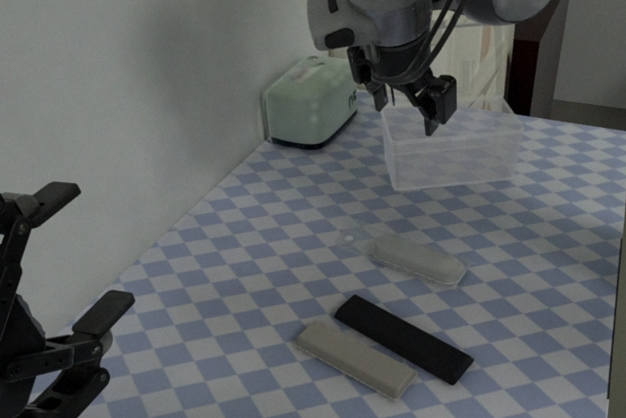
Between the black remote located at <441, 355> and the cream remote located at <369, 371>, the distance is eighty millimetres.
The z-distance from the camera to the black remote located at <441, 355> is six hundred thirty-six millimetres.
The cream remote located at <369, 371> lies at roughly six hundred twenty-one millimetres from the camera.
